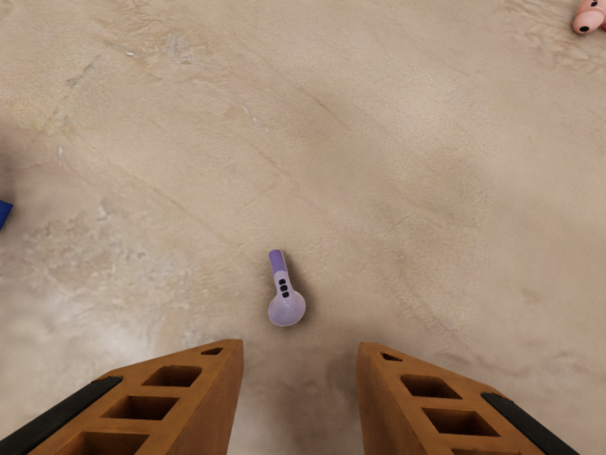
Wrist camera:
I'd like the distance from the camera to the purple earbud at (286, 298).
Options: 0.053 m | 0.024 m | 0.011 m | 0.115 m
0.115 m

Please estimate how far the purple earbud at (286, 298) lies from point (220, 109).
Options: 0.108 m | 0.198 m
0.108 m

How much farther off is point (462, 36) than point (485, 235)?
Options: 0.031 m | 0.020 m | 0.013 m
0.031 m

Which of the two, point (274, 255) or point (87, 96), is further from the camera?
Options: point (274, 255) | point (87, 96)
point (87, 96)

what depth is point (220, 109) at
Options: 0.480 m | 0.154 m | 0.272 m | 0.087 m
0.154 m

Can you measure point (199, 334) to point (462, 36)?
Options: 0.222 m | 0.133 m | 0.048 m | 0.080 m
0.222 m

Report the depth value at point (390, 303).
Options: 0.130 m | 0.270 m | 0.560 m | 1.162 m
0.130 m

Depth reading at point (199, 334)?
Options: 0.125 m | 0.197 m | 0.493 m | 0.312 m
0.125 m

